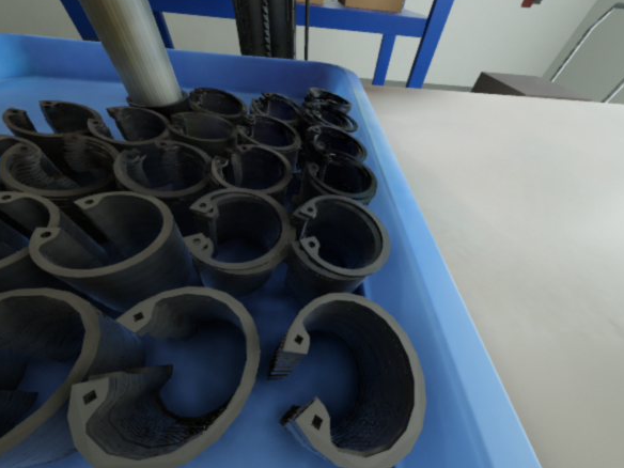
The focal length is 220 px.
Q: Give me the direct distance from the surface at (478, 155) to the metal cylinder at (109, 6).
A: 269 millimetres.
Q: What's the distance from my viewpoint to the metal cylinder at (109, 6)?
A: 103 millimetres.
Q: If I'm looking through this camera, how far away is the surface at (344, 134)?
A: 131 millimetres.
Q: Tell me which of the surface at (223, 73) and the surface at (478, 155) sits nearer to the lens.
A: The surface at (478, 155).
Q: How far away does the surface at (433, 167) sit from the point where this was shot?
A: 176 millimetres.
